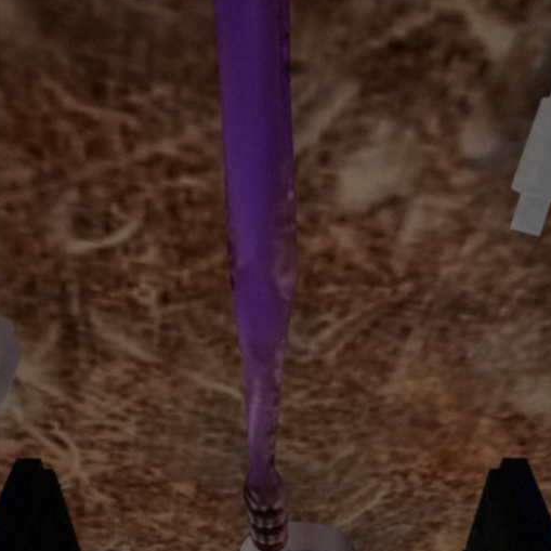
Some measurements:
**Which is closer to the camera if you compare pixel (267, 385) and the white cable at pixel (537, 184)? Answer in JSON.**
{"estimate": "white cable at pixel (537, 184)"}

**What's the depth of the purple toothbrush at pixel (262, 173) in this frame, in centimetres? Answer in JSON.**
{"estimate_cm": 12.6}

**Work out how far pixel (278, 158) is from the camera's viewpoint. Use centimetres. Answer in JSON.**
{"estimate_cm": 12.5}

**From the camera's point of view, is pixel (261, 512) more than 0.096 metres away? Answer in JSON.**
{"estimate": true}

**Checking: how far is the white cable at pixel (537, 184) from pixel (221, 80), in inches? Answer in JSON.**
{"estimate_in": 2.3}

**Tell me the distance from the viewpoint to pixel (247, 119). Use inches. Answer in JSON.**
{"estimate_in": 4.7}

